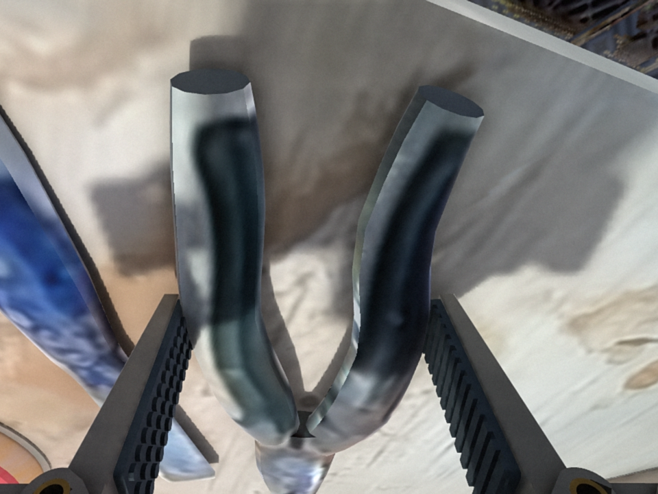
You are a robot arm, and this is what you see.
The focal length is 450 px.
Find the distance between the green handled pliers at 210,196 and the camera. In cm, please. 9.3 cm
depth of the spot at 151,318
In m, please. 0.116 m
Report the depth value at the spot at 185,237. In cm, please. 10.3 cm
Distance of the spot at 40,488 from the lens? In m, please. 0.070 m
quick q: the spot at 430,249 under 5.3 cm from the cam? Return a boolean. false
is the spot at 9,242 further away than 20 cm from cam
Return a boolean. false
